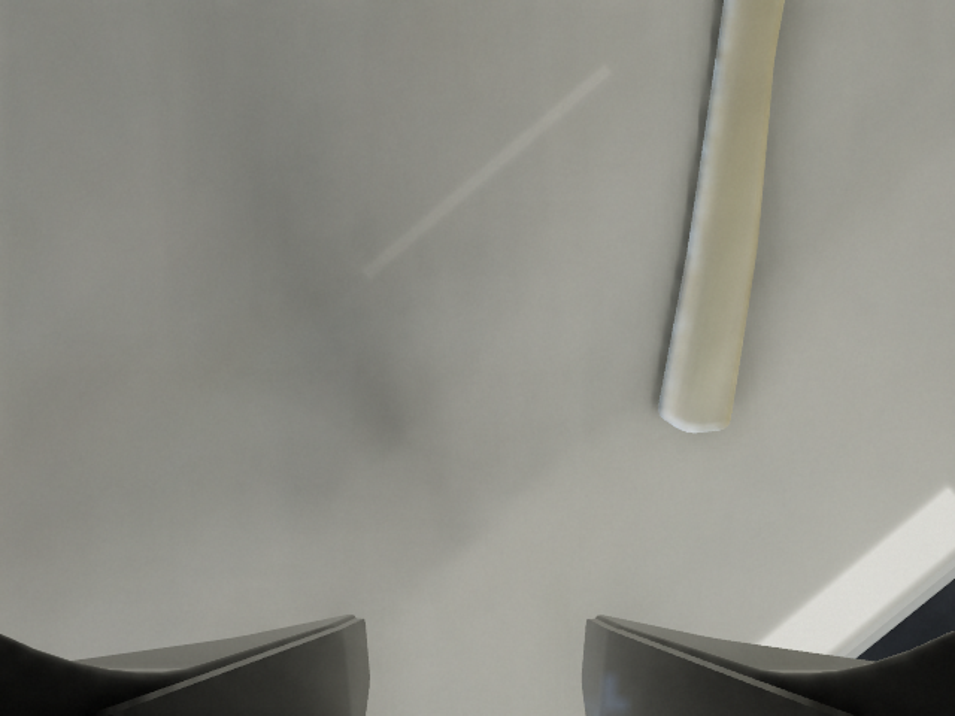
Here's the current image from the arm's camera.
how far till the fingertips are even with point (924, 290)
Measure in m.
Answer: approximately 0.050 m
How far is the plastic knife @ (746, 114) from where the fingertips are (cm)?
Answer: approximately 9.1 cm
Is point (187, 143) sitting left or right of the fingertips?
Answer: left
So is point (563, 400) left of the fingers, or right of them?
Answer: right
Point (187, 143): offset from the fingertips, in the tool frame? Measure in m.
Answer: left: 0.047 m / up: 0.049 m / forward: 0.061 m
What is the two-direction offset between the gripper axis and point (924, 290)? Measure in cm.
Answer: right: 7.4 cm / up: 2.8 cm
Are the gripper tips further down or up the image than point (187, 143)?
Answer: down
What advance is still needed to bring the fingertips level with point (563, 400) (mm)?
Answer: approximately 43 mm
